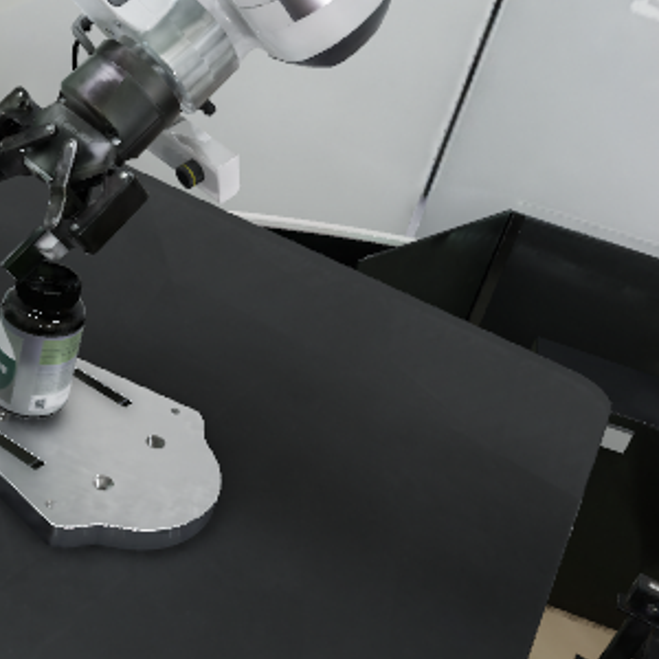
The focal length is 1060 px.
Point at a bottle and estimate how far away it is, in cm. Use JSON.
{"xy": [51, 321], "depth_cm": 77.9}
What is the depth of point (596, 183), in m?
1.851
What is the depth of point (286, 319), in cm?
108.6
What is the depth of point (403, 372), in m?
1.052
